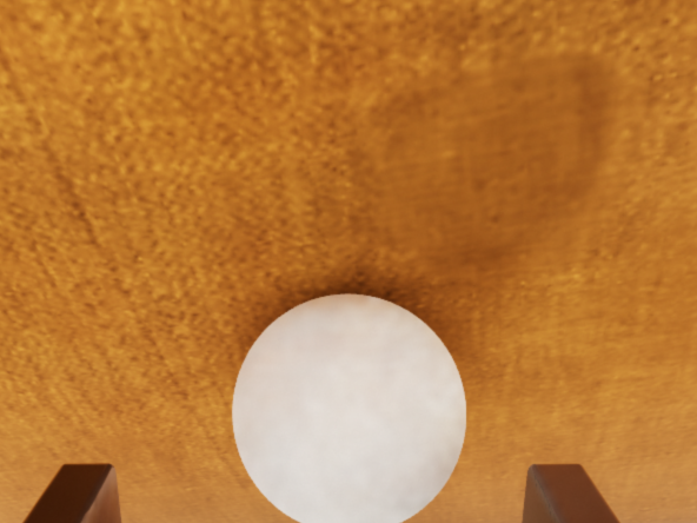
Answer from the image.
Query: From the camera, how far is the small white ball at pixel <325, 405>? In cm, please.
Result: 8.4 centimeters
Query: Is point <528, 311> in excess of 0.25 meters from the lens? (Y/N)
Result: N
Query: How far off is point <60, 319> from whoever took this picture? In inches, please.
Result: 4.4 inches
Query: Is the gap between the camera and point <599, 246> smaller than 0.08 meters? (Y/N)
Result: N
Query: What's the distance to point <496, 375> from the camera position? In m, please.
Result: 0.126 meters
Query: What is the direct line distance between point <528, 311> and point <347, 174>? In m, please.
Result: 0.044 meters
